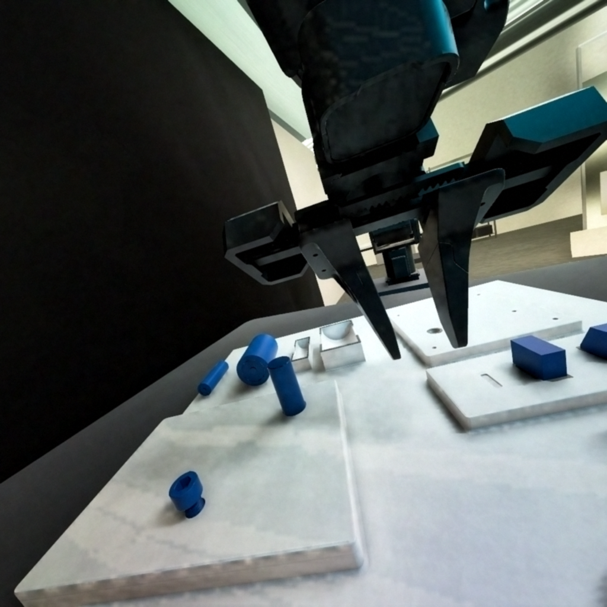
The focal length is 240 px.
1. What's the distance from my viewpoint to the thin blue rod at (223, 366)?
28.3 centimeters
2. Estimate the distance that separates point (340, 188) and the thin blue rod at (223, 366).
23.4 centimeters
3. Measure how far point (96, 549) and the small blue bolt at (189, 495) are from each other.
5.1 centimeters
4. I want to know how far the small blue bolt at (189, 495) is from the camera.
10.7 centimeters
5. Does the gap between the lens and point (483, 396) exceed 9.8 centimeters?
Yes
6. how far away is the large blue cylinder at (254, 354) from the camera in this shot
23.2 centimeters
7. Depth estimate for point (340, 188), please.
13.4 centimeters
